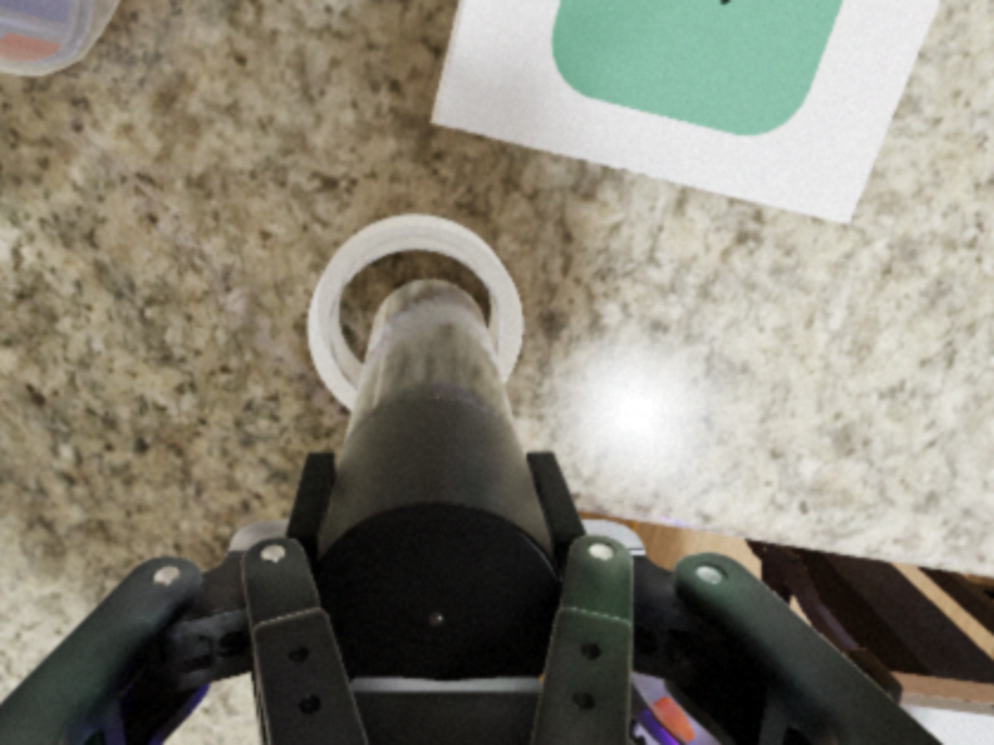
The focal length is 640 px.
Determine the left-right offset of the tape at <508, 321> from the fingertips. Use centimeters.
Best guess: 3.9 cm to the right.

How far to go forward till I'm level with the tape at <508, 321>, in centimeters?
12.4 cm along the approach axis.

